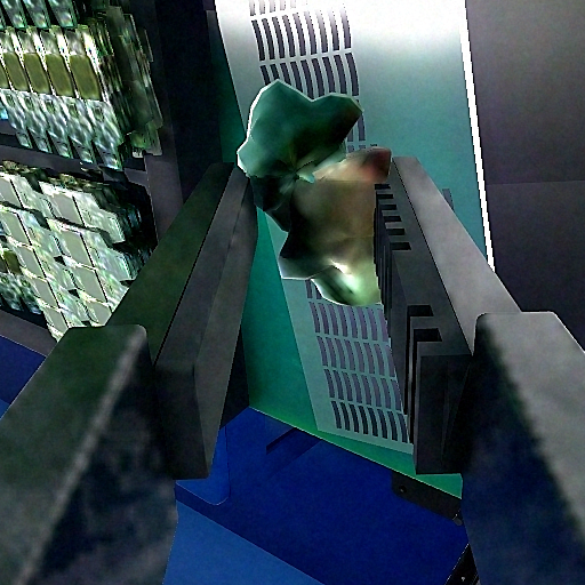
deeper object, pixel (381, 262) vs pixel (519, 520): pixel (381, 262)
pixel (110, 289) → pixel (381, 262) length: 25.0 cm
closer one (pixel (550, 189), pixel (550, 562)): pixel (550, 562)
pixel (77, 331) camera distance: 4.7 cm
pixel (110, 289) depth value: 31.0 cm
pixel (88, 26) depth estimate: 22.6 cm
